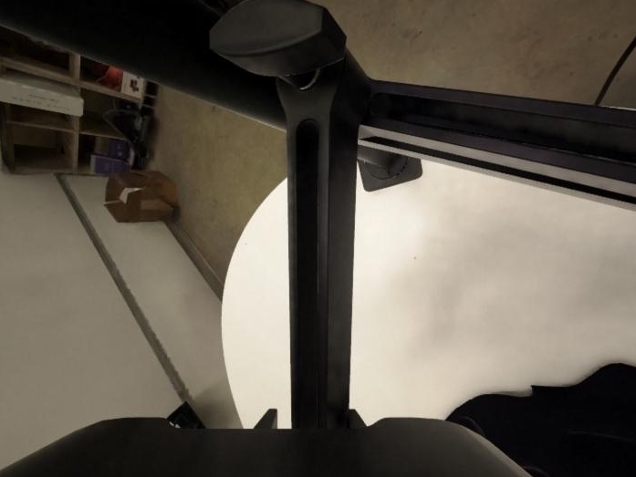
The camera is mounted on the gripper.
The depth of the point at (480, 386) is 28 cm.
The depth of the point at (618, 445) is 20 cm.
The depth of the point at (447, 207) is 26 cm.
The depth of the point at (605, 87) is 30 cm.
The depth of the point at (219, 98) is 8 cm.
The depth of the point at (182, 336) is 135 cm.
